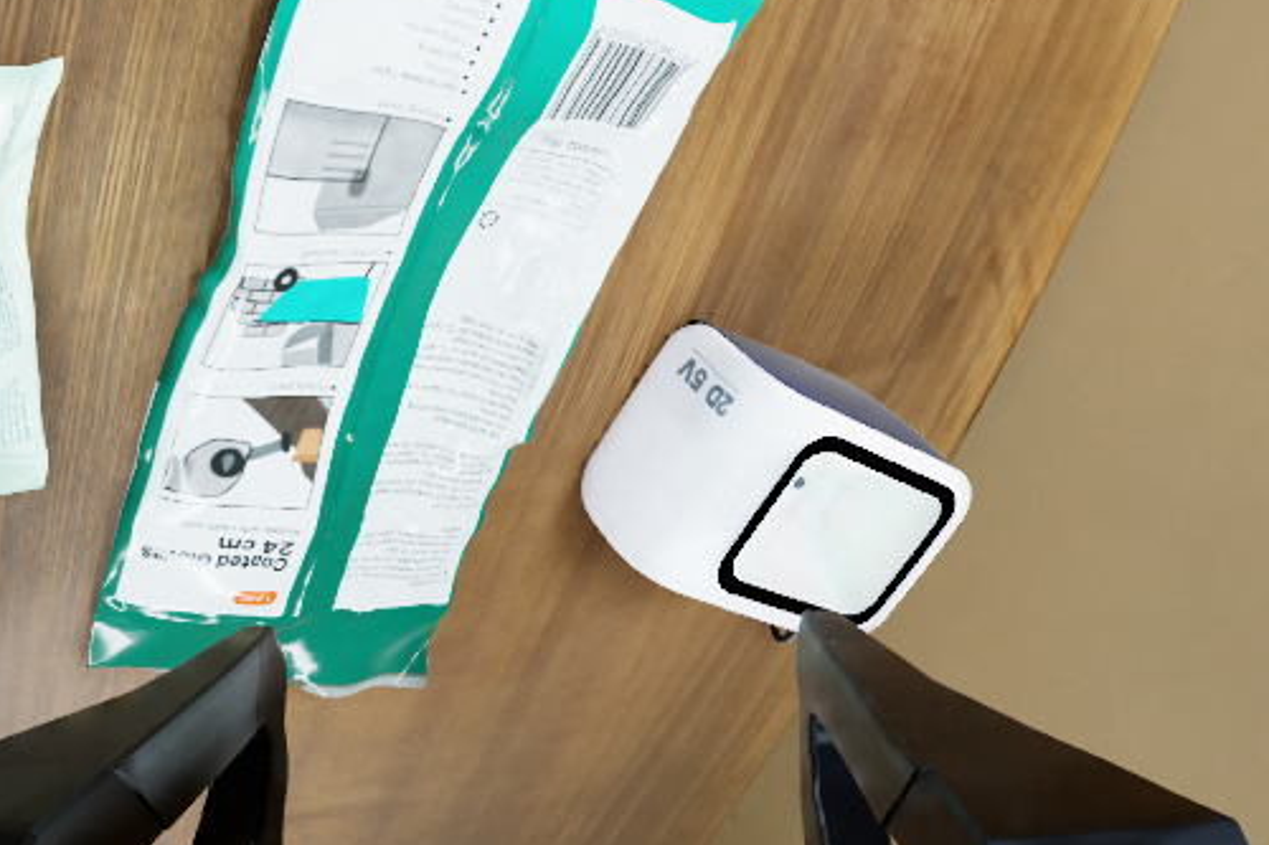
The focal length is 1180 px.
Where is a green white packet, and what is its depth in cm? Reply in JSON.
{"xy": [420, 125], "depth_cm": 31.6}
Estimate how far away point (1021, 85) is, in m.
0.461
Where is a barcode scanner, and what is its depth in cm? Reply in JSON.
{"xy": [777, 526], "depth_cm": 45.9}
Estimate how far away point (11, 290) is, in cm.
27.9
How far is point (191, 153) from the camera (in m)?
0.299
